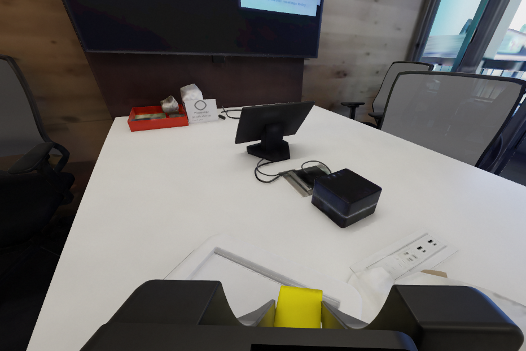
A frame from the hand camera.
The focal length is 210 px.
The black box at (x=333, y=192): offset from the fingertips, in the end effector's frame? right by 8.7 cm / down by 5.2 cm / forward by 32.5 cm
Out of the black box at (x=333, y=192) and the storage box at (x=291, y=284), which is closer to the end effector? the storage box
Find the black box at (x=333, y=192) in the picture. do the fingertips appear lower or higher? lower
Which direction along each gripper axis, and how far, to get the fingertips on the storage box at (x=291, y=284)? left by 0.4 cm / down by 5.0 cm / forward by 6.5 cm
